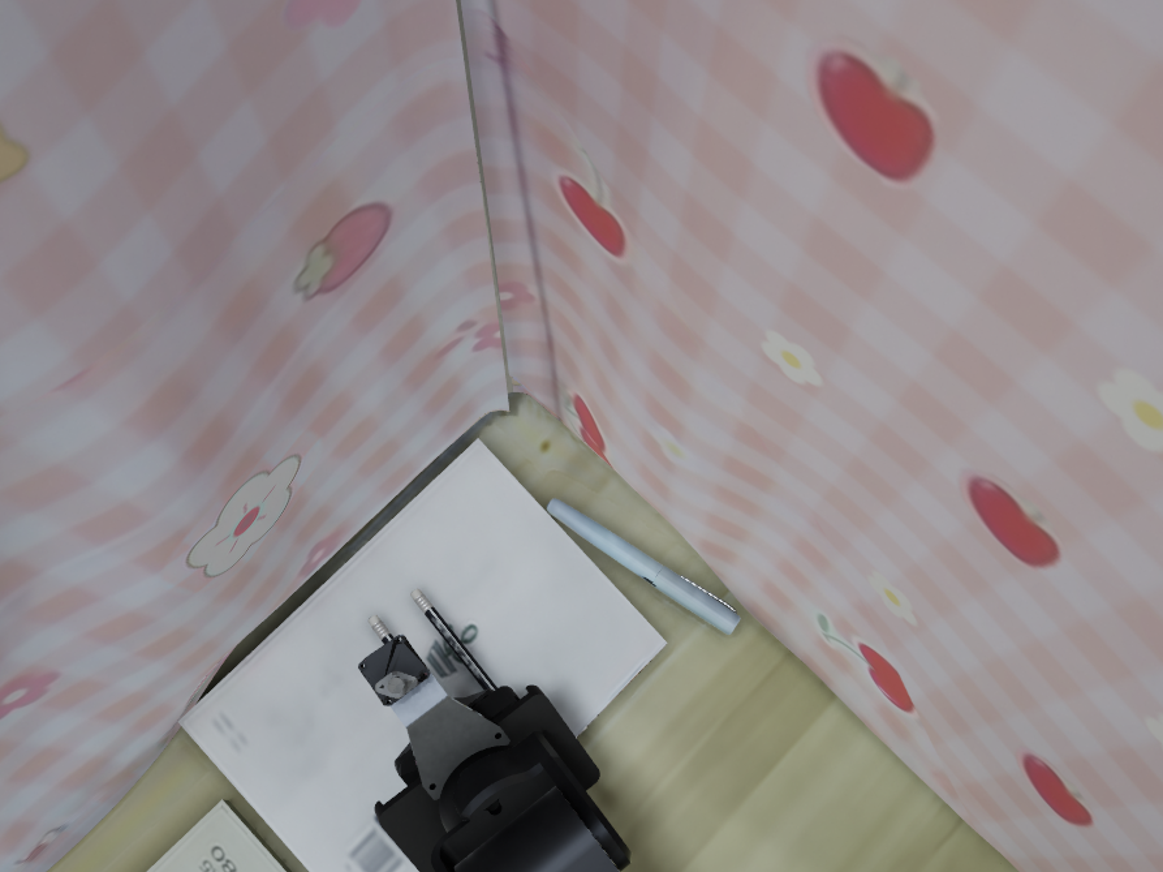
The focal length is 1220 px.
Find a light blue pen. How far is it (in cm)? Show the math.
Position in the image: (598, 533)
Edges: (548, 502), (657, 574)
Apparent span = √((657 - 548)² + (574 - 502)²) = 131 px
True span ≈ 8.3 cm
Depth = focal length · true span / apparent span = 1220 · 8.3 / 131 = 77.3 cm
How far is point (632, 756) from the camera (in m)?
0.740
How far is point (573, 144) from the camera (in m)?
0.465
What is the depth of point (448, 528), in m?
0.762
